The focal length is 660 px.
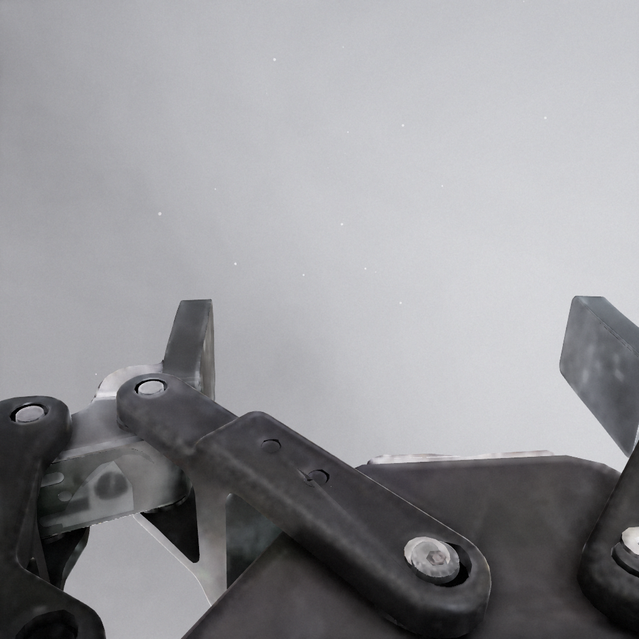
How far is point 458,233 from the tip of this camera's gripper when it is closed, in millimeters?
169

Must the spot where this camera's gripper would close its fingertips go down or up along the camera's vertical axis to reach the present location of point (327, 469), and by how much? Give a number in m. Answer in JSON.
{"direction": "down", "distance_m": 0.022}

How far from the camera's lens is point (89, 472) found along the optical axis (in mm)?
106

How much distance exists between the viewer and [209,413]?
104 millimetres

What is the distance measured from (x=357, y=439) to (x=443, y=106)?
0.561 ft

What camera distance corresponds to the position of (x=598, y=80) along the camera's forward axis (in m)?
0.32

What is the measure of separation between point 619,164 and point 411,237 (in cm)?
10.7

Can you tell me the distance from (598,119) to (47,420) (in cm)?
30.3

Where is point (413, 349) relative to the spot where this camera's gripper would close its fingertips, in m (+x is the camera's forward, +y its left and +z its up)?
(0.161, -0.031, -0.018)

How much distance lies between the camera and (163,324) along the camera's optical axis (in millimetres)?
333

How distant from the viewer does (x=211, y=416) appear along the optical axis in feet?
0.34

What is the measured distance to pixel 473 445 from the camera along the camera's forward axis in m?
0.34

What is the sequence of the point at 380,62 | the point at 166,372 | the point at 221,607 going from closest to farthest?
1. the point at 221,607
2. the point at 166,372
3. the point at 380,62

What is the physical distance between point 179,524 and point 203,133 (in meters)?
0.25

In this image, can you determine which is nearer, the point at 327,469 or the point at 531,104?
the point at 327,469

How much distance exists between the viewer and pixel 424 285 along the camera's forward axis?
0.33 meters

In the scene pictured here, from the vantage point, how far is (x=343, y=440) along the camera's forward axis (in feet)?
1.11

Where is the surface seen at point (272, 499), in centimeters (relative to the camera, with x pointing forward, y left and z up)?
(8.3, 0.6, -2.3)

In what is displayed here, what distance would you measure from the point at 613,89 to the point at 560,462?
278 millimetres

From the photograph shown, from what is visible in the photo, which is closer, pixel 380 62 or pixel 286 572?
pixel 286 572

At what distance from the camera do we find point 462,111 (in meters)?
0.32

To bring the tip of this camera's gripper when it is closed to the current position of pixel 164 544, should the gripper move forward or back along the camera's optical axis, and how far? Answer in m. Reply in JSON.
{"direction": "back", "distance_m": 0.059}

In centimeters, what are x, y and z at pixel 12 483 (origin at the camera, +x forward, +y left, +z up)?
(8.9, 4.1, -2.2)

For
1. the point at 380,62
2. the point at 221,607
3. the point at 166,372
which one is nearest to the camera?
the point at 221,607

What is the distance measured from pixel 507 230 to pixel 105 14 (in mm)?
221

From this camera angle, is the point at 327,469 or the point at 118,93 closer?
the point at 327,469

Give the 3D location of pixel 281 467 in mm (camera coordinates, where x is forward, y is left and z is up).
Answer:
(86, 5, -19)
